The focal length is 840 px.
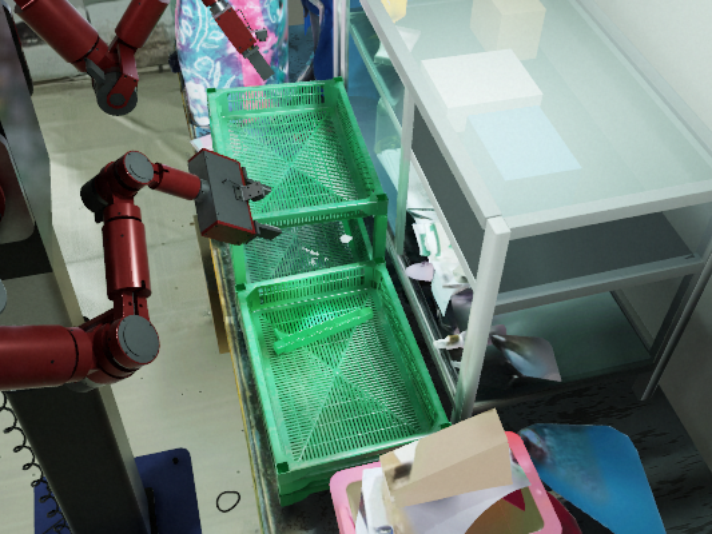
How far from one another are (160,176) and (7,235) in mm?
242

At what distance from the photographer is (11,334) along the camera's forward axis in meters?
1.086

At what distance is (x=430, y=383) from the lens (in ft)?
4.677

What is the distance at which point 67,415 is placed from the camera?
167.2cm

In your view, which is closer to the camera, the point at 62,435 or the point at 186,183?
the point at 186,183

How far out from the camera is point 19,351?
3.545ft

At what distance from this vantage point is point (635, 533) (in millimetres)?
1307

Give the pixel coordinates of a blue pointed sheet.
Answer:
(616, 481)

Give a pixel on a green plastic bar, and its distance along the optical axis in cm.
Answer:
(349, 319), 159.1 cm

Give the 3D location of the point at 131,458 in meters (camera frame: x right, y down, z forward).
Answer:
(-0.542, 0.463, 2.036)

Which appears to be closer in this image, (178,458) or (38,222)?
(38,222)

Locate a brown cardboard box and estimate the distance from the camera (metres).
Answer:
[461, 453], 1.226 metres

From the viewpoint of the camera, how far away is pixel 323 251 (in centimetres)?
181.9

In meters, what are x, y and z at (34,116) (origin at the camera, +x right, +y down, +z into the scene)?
(-0.535, -0.250, 1.402)

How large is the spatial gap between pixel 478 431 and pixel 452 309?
0.337 m

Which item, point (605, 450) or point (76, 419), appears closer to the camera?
point (605, 450)

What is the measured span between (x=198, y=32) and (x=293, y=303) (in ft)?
2.270

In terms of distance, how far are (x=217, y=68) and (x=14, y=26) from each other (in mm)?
682

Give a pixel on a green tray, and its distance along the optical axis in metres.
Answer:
[219,100], 1.771 metres

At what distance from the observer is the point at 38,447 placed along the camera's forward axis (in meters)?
1.721

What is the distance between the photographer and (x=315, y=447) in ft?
4.733
